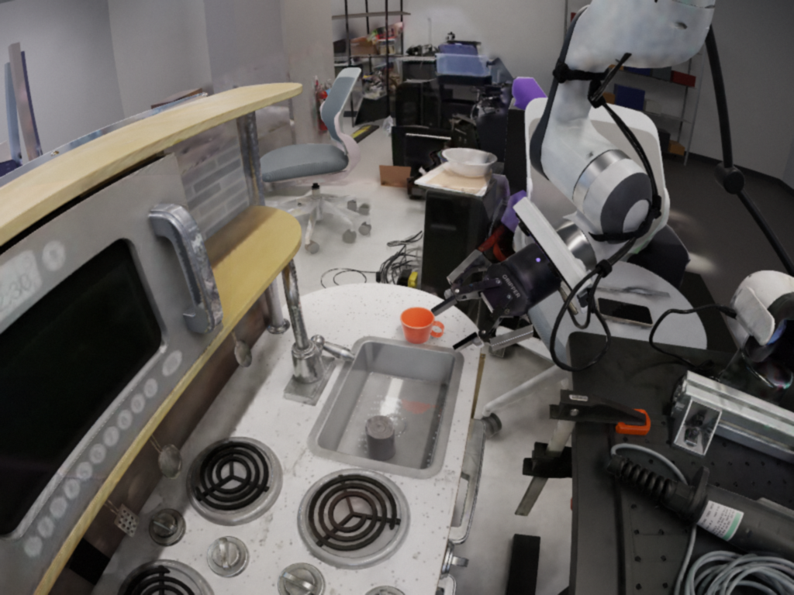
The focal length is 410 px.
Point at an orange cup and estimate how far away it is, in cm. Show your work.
Location: (424, 319)
Opposite edges: (418, 306), (426, 340)
Size in pixels = sqrt((426 - 418)^2 + (340 - 306)^2) = 35 px
Real size ≈ 6.1 cm
Distance from the camera = focal length * real size / size in pixels = 410 * 6.1 / 35 = 71.5 cm
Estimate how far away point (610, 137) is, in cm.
100.0
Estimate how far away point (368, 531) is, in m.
0.406
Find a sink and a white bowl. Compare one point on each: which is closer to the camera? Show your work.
Sink: pixel (360, 384), depth ≈ 69.2 cm
White bowl: pixel (451, 156), depth ≈ 157.3 cm
Depths: 69.2 < 157.3
Closer: sink
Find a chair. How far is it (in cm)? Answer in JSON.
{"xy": [324, 164], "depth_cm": 194.7}
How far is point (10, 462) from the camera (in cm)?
14.5
